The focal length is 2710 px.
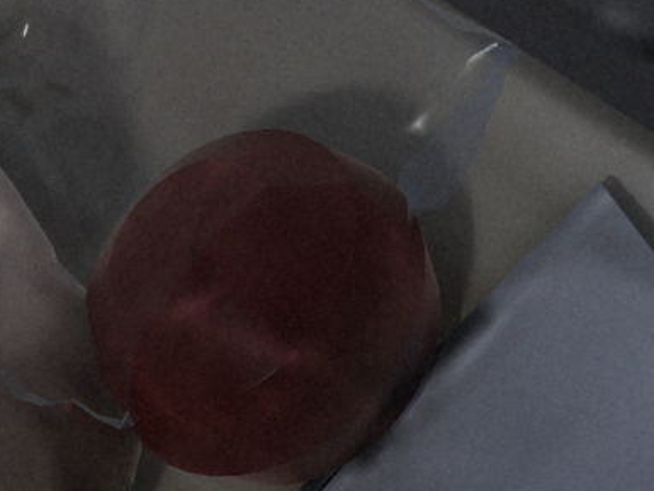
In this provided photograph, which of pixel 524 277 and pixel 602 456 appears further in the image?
pixel 524 277

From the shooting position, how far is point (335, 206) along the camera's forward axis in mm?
594

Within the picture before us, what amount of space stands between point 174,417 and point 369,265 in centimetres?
5.4

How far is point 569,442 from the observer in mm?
588

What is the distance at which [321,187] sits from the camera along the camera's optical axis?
0.60 metres

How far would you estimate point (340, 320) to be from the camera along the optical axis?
0.59 metres

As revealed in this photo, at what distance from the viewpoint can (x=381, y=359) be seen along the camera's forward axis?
1.945 ft

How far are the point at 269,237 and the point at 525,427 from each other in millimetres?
71

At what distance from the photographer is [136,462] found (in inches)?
24.73

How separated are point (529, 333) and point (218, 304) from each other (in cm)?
7.3

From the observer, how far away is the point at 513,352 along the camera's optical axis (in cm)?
60.9

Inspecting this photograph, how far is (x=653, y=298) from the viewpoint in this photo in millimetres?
596

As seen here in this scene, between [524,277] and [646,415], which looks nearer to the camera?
[646,415]

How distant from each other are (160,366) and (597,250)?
0.10 m

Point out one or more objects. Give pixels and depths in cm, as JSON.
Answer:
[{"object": "dark red tomato", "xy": [359, 333], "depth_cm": 58.9}]

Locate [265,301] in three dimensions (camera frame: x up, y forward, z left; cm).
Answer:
(-1.2, 58.4, 1.3)

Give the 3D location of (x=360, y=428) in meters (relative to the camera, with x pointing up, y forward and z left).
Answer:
(-0.041, 0.602, -0.008)
